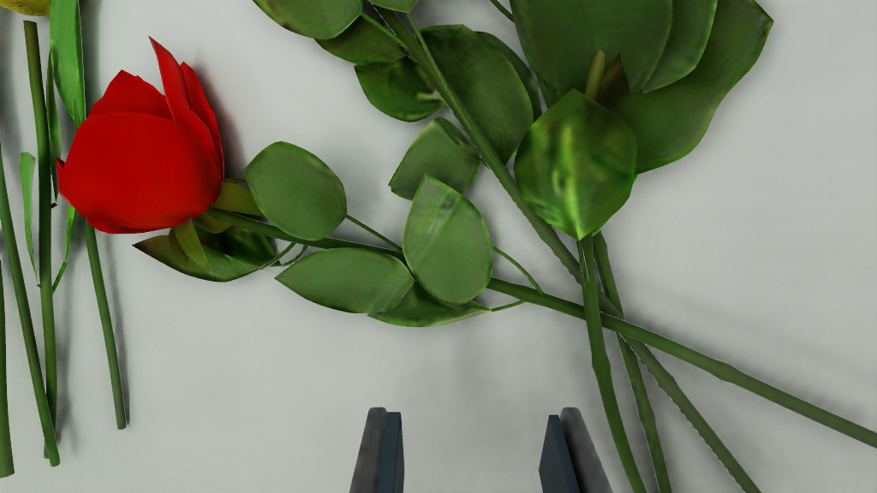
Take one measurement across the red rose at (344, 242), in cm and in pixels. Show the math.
Physical size ≈ 16.6 cm
Endpoints: (88, 116), (485, 312)
Size in pixels = sqrt((485 - 88)^2 + (312 - 116)^2) = 443 px
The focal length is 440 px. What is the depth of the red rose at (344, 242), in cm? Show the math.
Depth = focal length * physical size / size in pixels = 440 * 16.6 / 443 = 16.5 cm
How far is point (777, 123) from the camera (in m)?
0.162
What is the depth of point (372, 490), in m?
0.079
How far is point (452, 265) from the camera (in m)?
0.172
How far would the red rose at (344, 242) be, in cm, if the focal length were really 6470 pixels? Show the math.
Depth = focal length * physical size / size in pixels = 6470 * 16.6 / 443 = 242.4 cm
